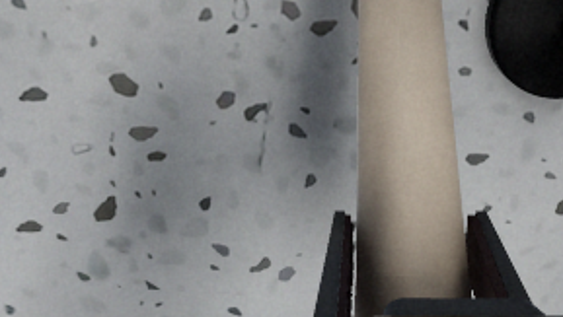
Measured in 3D, the distance from the point at <269, 170> to the point at <41, 107> is 16.5 centimetres.
The direct distance between the point at <209, 247> and the point at <182, 185> works out to 5.7 centimetres.
The point at <526, 228> lies at a distance from the point at <548, 166> of about 5.8 centimetres.
Looking through the camera, the point at <41, 107> is about 41.3 centimetres away.
